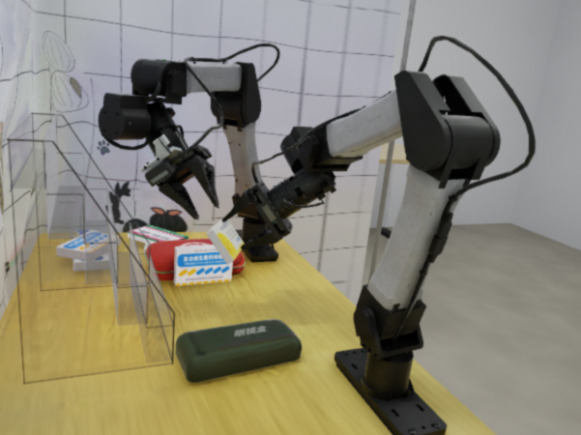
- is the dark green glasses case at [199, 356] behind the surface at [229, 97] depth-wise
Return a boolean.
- False
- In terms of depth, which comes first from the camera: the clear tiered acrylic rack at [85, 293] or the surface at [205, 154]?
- The clear tiered acrylic rack at [85, 293]
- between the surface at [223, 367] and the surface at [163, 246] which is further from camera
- The surface at [163, 246]
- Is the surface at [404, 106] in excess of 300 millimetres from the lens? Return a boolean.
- True
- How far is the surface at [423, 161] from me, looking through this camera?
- Around 553 millimetres
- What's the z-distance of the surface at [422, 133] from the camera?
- Around 551 millimetres
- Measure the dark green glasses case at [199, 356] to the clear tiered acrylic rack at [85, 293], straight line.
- Around 181 millimetres
